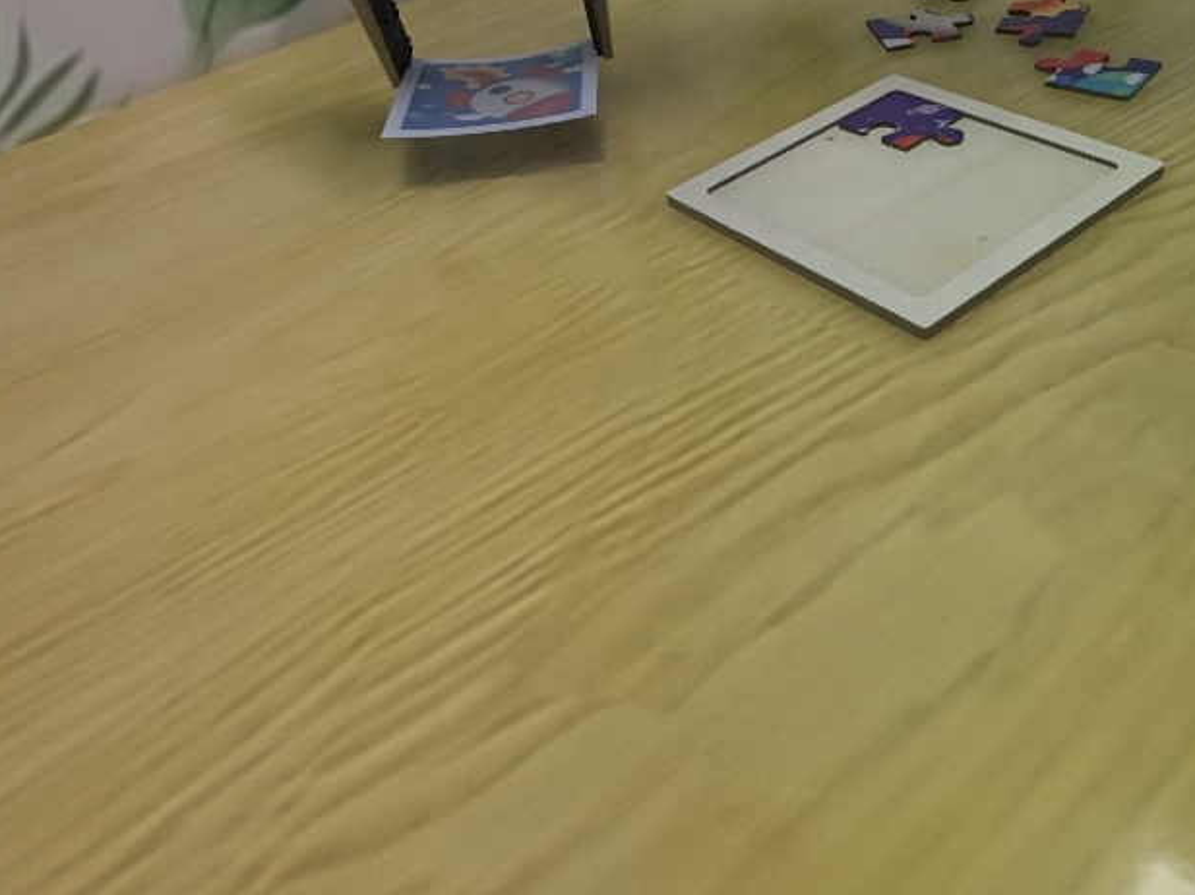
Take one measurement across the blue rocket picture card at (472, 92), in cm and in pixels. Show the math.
Physical span ≈ 7.5 cm
Endpoints: (393, 101), (596, 79)
Span in pixels = sqrt((596 - 393)^2 + (101 - 79)^2) = 204 px
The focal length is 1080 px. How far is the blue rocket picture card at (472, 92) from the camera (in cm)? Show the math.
Distance = focal length * physical span / span in pixels = 1080 * 7.5 / 204 = 39.7 cm
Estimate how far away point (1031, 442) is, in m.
0.250
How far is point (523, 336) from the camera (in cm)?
30.8
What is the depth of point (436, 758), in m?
0.205
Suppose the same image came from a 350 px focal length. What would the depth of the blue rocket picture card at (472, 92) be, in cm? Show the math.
Distance = focal length * physical span / span in pixels = 350 * 7.5 / 204 = 12.9 cm
